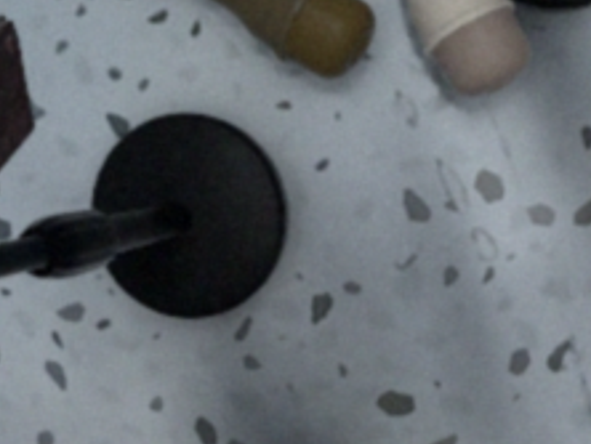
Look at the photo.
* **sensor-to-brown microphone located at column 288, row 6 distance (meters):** 0.295
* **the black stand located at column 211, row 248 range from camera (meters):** 0.343
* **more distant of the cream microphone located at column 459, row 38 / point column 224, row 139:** point column 224, row 139
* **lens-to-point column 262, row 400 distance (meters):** 0.366
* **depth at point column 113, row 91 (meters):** 0.368
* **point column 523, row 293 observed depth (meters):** 0.334
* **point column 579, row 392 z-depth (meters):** 0.333
